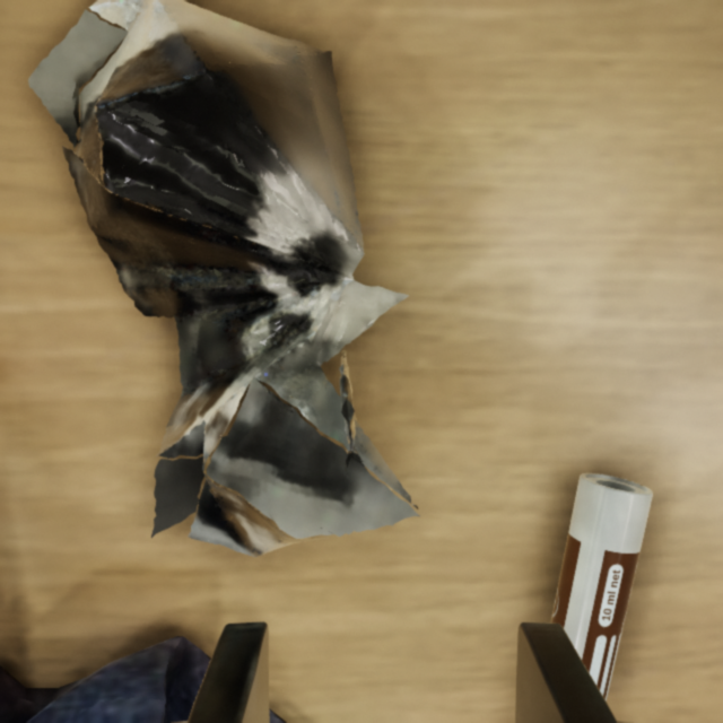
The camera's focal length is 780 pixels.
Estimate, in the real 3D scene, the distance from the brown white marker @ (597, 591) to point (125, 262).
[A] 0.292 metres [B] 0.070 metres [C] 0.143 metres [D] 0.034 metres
C

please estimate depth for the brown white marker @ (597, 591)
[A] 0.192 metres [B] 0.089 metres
A

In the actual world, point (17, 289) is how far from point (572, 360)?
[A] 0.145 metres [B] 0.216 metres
A

